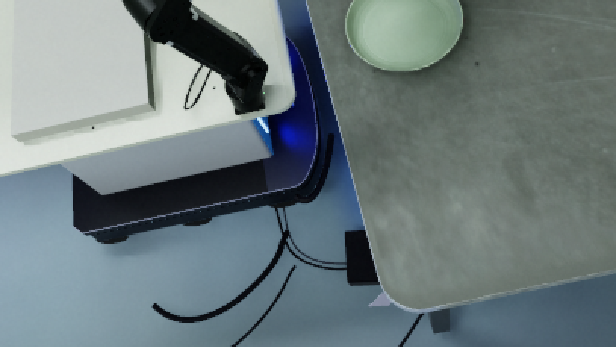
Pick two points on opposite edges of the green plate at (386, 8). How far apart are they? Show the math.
Physical span ≈ 19.7 cm
Edges: (345, 21), (463, 21)
Span in the image = 463 − 345 = 118 px
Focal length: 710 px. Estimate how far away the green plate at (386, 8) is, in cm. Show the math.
Distance = focal length × physical span ÷ span in the image = 710 × 19.7 ÷ 118 = 118.5 cm
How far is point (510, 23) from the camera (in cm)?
119.0
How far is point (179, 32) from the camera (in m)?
0.945
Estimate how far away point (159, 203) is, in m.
1.892
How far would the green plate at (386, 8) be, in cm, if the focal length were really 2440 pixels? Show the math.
Distance = focal length × physical span ÷ span in the image = 2440 × 19.7 ÷ 118 = 407.4 cm
